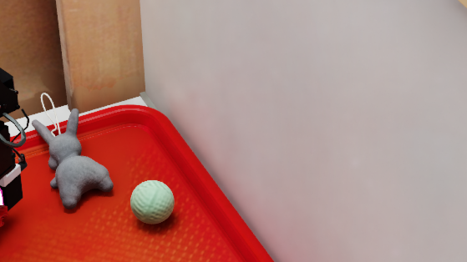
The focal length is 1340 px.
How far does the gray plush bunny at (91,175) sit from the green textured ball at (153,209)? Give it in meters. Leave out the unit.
0.08
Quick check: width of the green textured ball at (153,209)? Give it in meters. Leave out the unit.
0.04
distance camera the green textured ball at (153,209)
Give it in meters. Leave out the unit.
1.24
